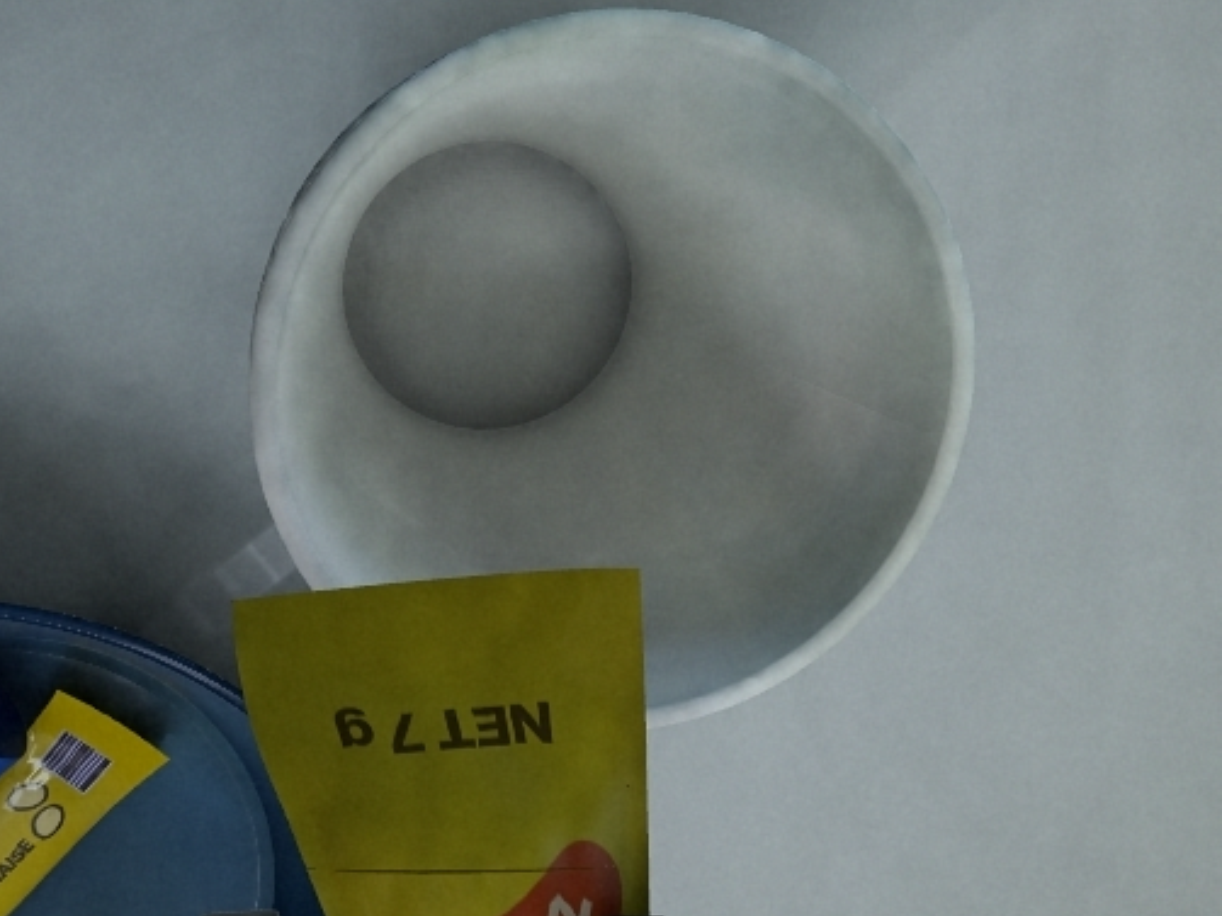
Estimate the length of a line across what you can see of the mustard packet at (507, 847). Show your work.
Real size ≈ 3.2 cm
Opposite edges: (301, 856), (648, 841)
Apparent size = √((648 − 301)² + (856 − 841)²) = 347 px
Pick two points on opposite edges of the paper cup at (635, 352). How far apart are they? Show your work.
Real size ≈ 8.8 cm
Opposite edges: (293, 211), (951, 483)
Apparent size = √((951 − 293)² + (483 − 211)²) = 712 px
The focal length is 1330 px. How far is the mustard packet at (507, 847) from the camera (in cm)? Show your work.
Distance = focal length × real size ÷ apparent size = 1330 × 3.2 ÷ 347 = 12.3 cm
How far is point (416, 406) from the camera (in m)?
0.27
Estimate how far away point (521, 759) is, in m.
0.12
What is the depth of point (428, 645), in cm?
12.3
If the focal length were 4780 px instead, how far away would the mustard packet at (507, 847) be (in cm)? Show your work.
Distance = focal length × real size ÷ apparent size = 4780 × 3.2 ÷ 347 = 44.1 cm
